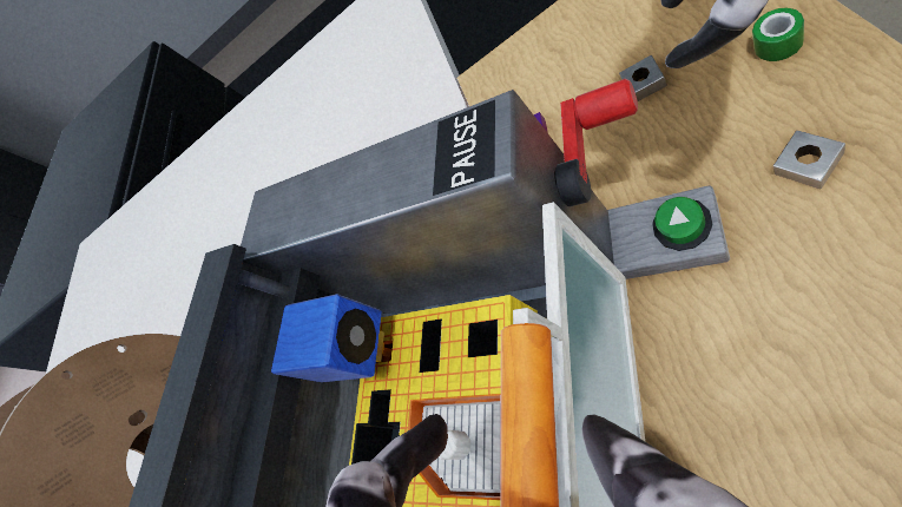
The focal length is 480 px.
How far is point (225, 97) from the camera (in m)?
1.589
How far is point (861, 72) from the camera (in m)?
0.303
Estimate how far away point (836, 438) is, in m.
0.240
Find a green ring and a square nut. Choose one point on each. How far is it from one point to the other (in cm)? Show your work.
Green ring: at (781, 28), depth ≈ 33.5 cm
Square nut: at (822, 145), depth ≈ 28.7 cm
Offset in the image plane ≈ 9.0 cm
Depth offset = 33.5 - 28.7 = 4.8 cm
Straight-line distance = √(offset in the image plane² + depth offset²) = √(9.0² + 4.8²) = 10.2 cm
